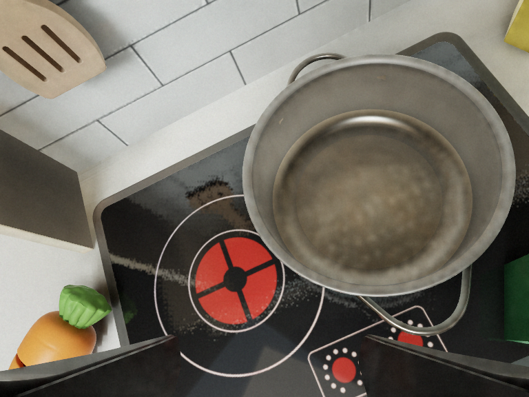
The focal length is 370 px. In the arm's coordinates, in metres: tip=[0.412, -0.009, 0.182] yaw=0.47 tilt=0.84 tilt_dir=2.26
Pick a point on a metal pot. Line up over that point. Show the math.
Metal pot: pixel (405, 202)
Where the gripper would land: (311, 338)
Error right in the picture: about 0.058 m
Error up in the picture: about 0.074 m
Picture right, in the arm's axes = (cos(yaw), sin(yaw)) = (cos(0.47), sin(0.47)) = (0.892, 0.453)
Picture up, in the arm's axes = (-sin(yaw), cos(yaw)) = (-0.453, 0.892)
Move = error right * picture right + error up * picture up = 0.058 * (0.892, 0.453) + 0.074 * (-0.453, 0.892) = (0.018, 0.092) m
Target = tip + move = (0.412, -0.009) + (0.018, 0.092) = (0.430, 0.083) m
Distance to move = sqrt(0.018^2 + 0.092^2) = 0.094 m
Lined up before the move (within 0.02 m)? 0.094 >= 0.02, so no
